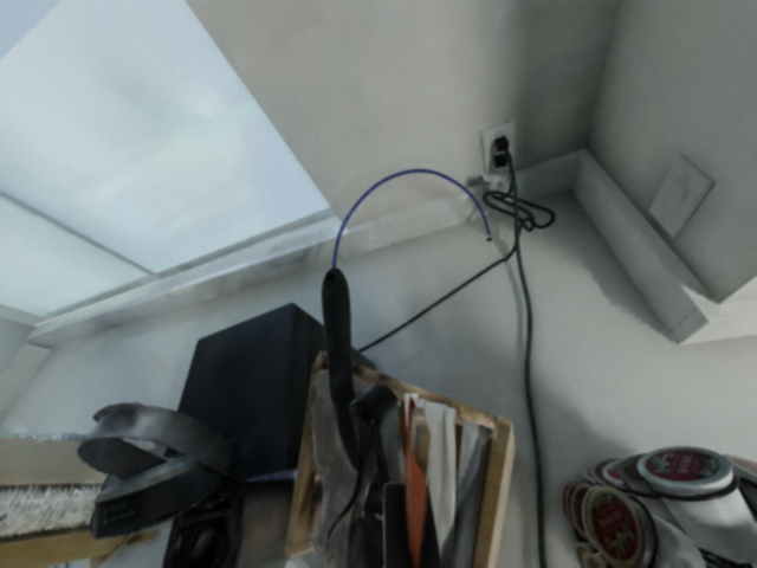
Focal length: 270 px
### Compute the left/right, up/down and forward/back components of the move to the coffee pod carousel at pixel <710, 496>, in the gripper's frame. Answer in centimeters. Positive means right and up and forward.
19.7, -7.8, 5.1

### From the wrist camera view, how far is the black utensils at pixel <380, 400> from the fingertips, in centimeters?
8.8

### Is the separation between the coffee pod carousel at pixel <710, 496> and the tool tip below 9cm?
nope

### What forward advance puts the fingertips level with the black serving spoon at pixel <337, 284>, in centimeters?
16.6

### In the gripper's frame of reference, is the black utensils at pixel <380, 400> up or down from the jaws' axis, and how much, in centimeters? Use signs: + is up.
-3.1

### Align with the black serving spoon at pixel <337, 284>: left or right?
left

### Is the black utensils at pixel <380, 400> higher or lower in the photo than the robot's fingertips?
higher

